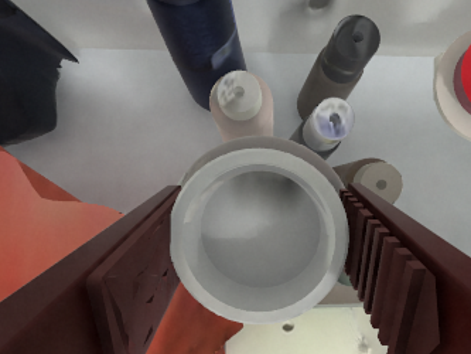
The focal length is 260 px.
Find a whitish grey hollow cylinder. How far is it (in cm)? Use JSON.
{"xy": [260, 254], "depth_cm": 7.8}
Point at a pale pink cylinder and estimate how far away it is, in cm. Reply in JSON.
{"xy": [253, 108], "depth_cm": 17.0}
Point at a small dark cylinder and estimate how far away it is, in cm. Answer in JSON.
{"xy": [338, 54], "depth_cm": 17.4}
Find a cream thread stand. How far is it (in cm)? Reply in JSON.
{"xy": [446, 109], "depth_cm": 16.0}
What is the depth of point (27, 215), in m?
0.137
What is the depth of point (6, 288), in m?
0.129
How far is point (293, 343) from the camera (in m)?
0.193
